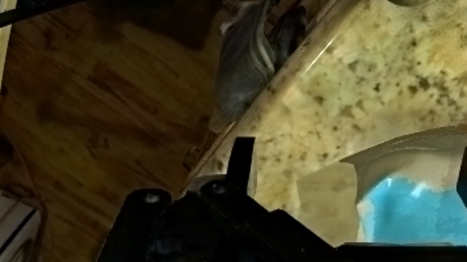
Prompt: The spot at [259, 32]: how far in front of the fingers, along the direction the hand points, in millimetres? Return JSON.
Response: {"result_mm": 240}

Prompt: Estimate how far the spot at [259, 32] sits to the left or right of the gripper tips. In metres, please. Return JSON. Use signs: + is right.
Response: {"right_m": -0.061}

